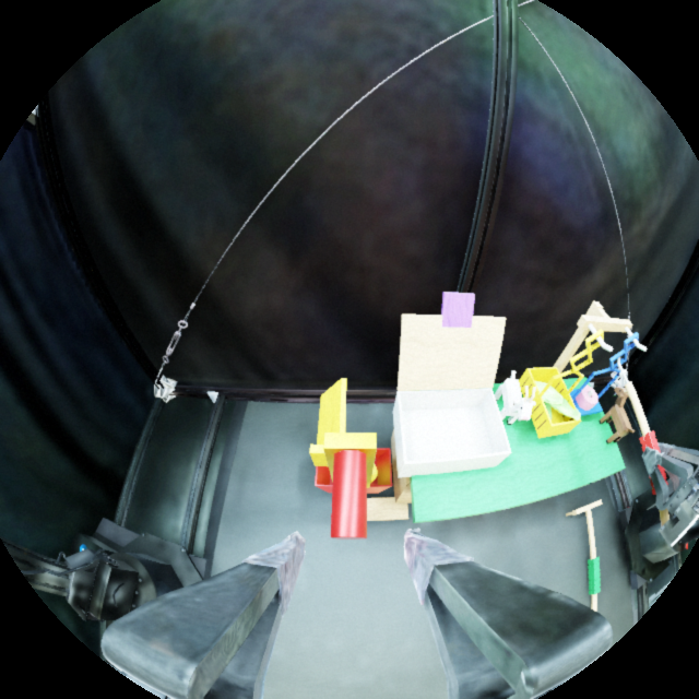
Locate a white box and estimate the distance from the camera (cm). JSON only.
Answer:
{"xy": [437, 389], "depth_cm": 31.0}

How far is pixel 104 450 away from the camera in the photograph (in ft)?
1.08

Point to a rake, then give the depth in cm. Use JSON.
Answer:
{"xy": [590, 524], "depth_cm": 28.0}

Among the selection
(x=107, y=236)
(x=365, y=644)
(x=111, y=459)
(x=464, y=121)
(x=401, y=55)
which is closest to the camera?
(x=401, y=55)

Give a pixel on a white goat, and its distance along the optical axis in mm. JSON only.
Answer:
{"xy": [519, 410], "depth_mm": 269}

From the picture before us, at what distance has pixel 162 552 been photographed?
28.2 cm

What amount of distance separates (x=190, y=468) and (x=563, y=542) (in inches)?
27.81

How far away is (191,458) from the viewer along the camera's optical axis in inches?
17.34

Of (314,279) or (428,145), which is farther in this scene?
(314,279)

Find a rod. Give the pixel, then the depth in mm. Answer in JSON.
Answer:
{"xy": [646, 435], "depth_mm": 169}

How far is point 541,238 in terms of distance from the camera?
0.29m

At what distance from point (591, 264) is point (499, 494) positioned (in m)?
0.38

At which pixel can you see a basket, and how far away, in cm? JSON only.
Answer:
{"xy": [538, 417], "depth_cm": 28.5}

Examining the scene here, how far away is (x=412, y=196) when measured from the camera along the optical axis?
0.887 feet

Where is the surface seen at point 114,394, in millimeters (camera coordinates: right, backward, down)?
(-441, -374, 85)

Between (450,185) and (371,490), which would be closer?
(450,185)

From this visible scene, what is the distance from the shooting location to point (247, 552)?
329mm

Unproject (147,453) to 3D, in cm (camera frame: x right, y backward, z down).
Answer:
(-42.3, -43.6, 21.9)

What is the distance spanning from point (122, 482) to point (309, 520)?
38.9cm

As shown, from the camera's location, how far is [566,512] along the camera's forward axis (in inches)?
13.01

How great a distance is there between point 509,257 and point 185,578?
67.4cm

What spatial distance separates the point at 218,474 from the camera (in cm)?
42.2
